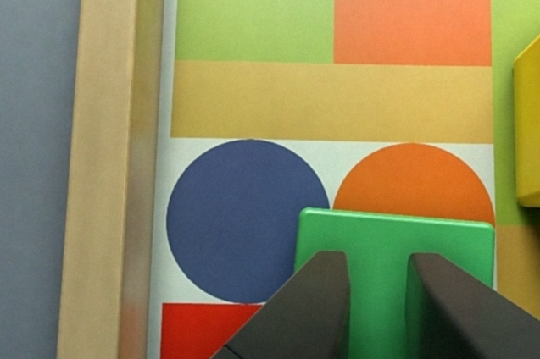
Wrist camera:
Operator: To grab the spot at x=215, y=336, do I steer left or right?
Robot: left
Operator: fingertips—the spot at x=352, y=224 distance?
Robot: about 1.0 centimetres
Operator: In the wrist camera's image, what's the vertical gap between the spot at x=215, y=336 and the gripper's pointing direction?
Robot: down 2.4 centimetres
